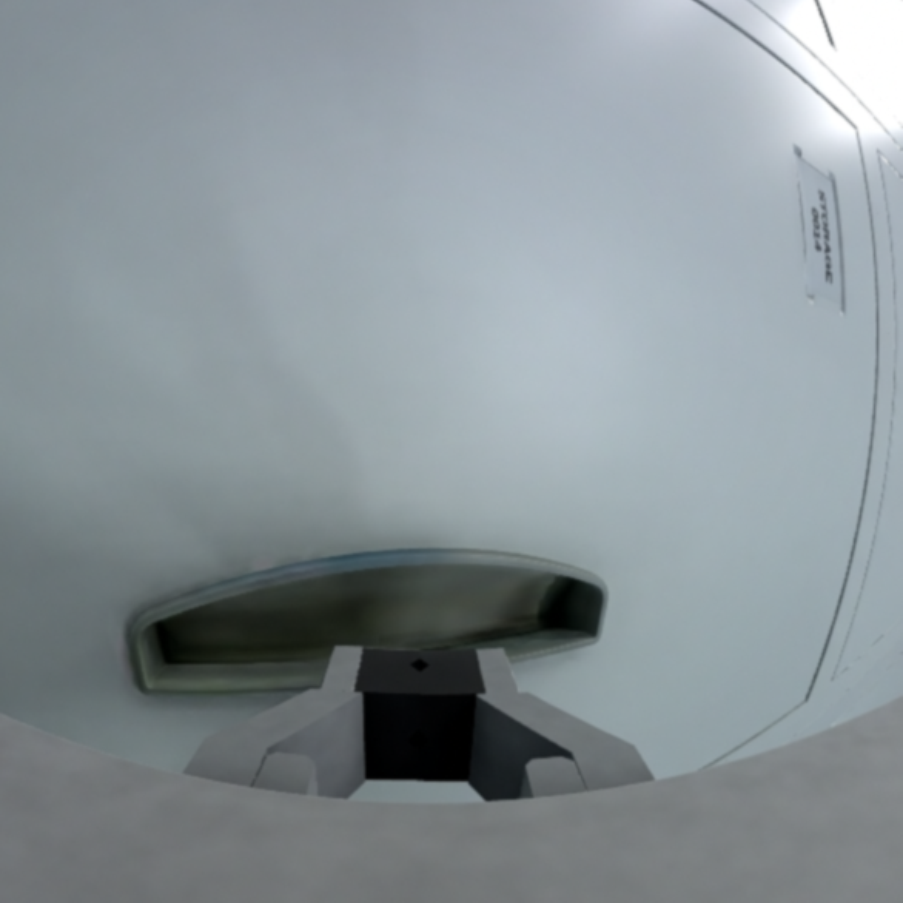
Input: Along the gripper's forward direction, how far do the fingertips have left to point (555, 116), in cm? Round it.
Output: About 2 centimeters.
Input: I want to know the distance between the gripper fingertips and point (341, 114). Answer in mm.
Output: The fingertips are 108 millimeters from point (341, 114).
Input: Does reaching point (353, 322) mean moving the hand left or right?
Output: I'd say left.
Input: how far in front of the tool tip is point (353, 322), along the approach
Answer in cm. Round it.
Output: Something like 1 centimeter.
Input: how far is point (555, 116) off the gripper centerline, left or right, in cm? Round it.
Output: 3 centimeters to the right, roughly.
